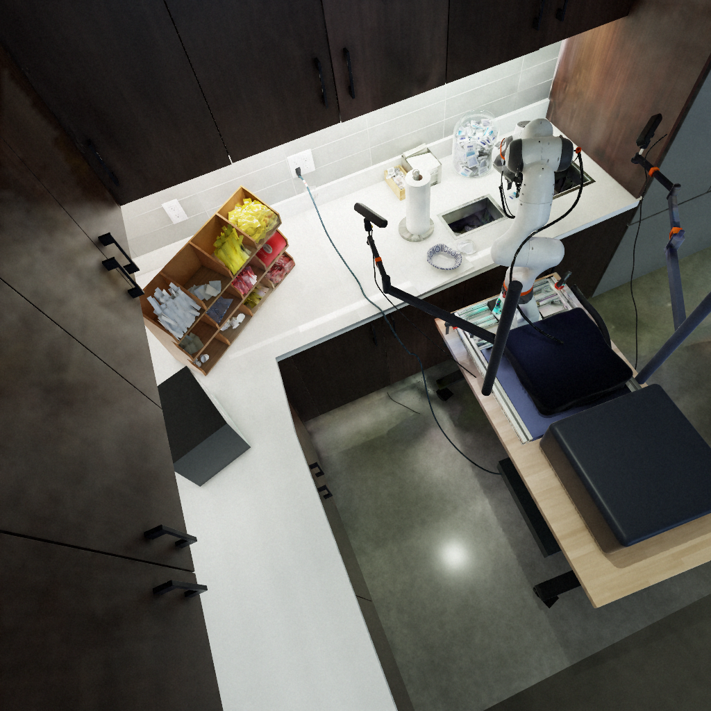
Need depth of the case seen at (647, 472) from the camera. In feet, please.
Roughly 4.7ft from the viewpoint.
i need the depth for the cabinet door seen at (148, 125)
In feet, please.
I'd estimate 4.8ft.
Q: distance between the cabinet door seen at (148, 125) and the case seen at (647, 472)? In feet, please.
Around 6.3ft.
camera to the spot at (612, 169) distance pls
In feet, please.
The depth is 7.2ft.
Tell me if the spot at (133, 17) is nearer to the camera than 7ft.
Yes.
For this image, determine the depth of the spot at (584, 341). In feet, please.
Depth: 5.7ft.
